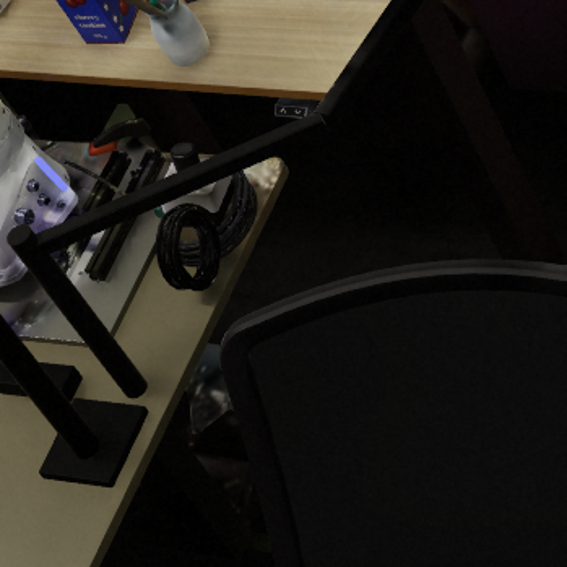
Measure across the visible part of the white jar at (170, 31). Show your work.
Physical size: about 6.4 cm
Edge pixels: (156, 41), (194, 15)
Apparent size = sqrt((194 - 156)^2 + (41 - 15)^2) = 46 px
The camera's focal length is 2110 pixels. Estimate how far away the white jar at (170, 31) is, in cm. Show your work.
Distance from the camera = focal length * physical size / apparent size = 2110 * 6.4 / 46 = 293.6 cm
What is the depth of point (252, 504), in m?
3.516
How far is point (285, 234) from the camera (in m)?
3.887
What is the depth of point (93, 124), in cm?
433.3
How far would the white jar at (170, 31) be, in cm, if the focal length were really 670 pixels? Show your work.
Distance from the camera = focal length * physical size / apparent size = 670 * 6.4 / 46 = 93.2 cm
